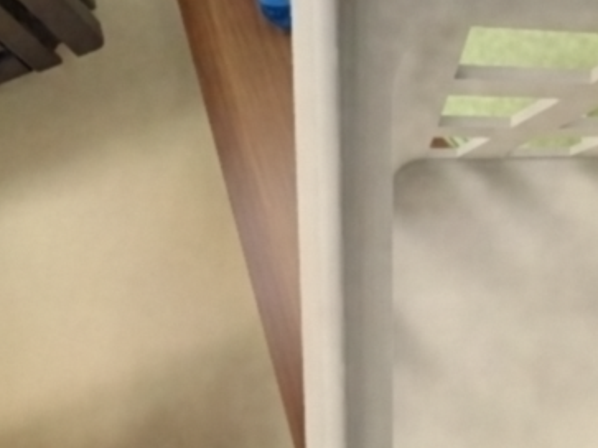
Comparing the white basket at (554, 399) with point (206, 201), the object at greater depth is point (206, 201).
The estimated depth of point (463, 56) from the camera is 0.21 m.
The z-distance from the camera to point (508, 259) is 0.12 m.
